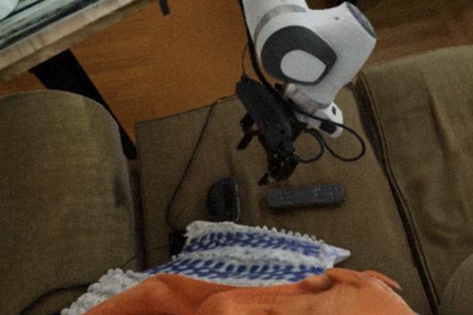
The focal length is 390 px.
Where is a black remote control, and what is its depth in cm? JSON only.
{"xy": [289, 198], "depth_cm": 89.8}
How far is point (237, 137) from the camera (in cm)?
96.1
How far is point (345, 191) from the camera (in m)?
0.934
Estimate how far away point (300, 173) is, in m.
0.938
